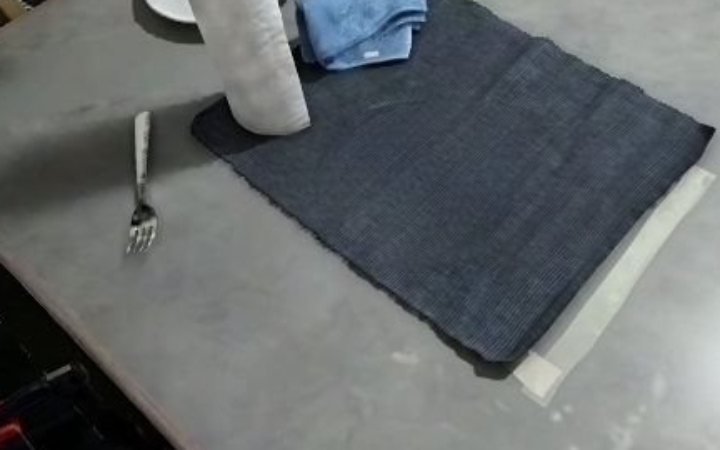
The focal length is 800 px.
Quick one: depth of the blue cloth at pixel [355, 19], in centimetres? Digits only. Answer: 85.9
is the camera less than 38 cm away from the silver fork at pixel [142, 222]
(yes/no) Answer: no
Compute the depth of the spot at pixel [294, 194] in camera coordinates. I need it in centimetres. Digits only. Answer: 76.5
